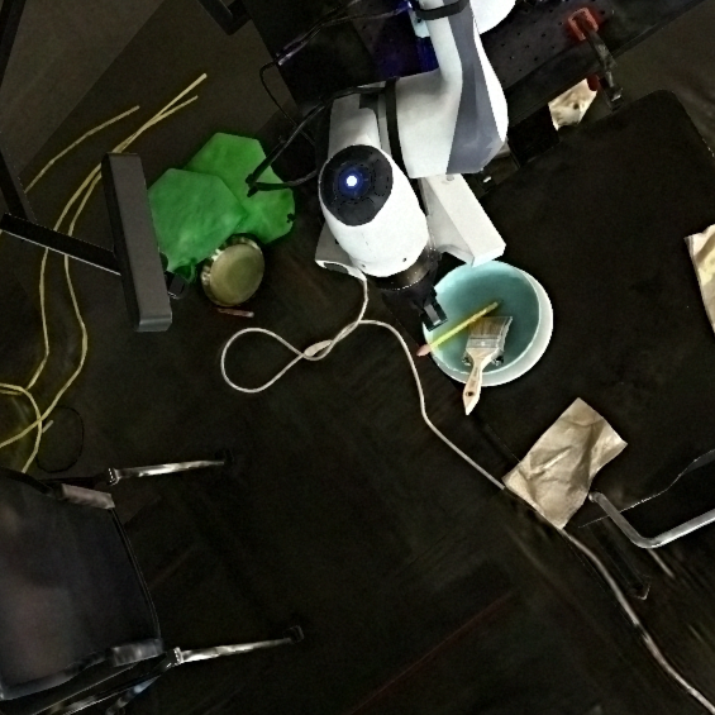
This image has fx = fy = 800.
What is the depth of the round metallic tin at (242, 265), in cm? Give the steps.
Real size ≈ 20.3 cm
Edges: (207, 297), (261, 249)
Apparent size = √((261 − 207)² + (297 − 249)²) = 72 px
Depth = focal length × real size / apparent size = 800 × 20.3 / 72 = 225.6 cm
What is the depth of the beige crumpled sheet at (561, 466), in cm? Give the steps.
Real size ≈ 15.8 cm
Edges: (531, 504), (603, 417)
Apparent size = √((603 − 531)² + (504 − 417)²) = 113 px
Depth = focal length × real size / apparent size = 800 × 15.8 / 113 = 111.9 cm
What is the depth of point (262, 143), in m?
2.279
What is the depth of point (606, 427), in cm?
111.5
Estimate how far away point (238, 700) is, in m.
2.114
